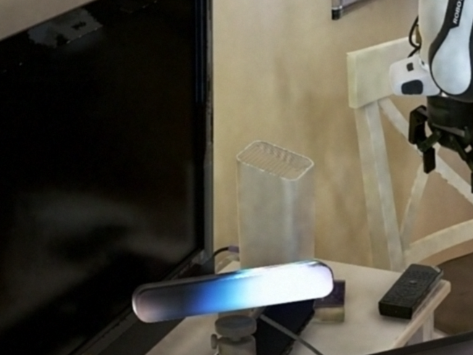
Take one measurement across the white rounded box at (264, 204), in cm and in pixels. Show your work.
Real span ≈ 12.7 cm
Opposite edges: (237, 205), (315, 203)
Apparent span = √((315 - 237)² + (205 - 203)²) = 78 px
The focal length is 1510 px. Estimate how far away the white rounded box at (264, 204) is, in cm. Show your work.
Depth = focal length × real span / apparent span = 1510 × 12.7 / 78 = 245.9 cm
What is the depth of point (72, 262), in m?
1.855
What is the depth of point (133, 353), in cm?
203.6
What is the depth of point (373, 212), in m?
2.693
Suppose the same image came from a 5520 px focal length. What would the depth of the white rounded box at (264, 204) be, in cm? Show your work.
Depth = focal length × real span / apparent span = 5520 × 12.7 / 78 = 898.8 cm
